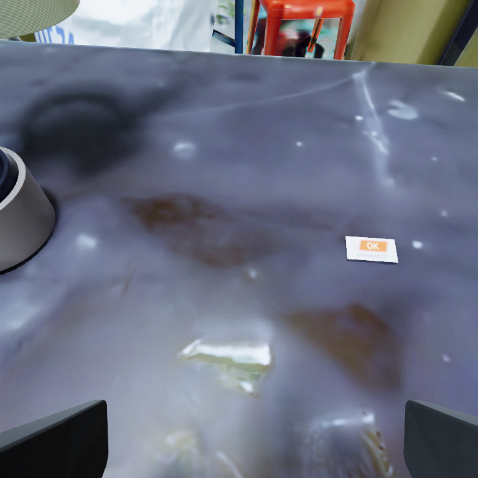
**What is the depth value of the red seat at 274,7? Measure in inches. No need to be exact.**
53

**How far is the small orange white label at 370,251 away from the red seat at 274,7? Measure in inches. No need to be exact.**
60

